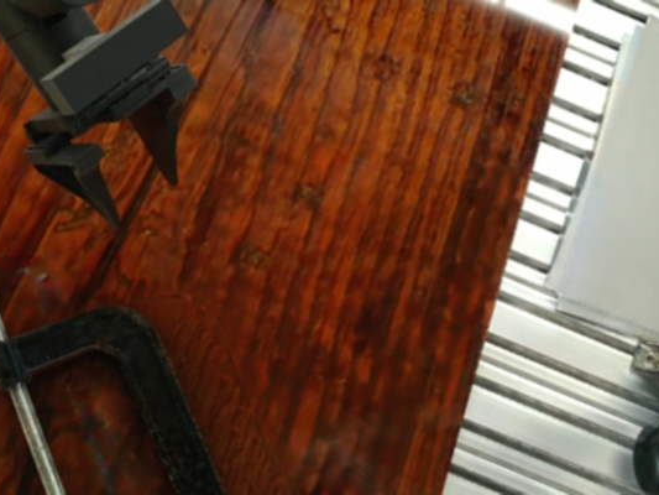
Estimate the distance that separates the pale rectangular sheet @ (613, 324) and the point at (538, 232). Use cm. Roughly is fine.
11
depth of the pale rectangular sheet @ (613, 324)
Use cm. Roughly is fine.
112
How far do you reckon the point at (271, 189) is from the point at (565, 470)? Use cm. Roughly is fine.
35
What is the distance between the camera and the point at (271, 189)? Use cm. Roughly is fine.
111
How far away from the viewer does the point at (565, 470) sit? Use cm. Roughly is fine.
109
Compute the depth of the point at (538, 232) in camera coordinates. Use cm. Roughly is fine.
114
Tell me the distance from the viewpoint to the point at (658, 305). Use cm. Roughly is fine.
113
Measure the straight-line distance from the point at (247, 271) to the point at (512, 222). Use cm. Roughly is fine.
24
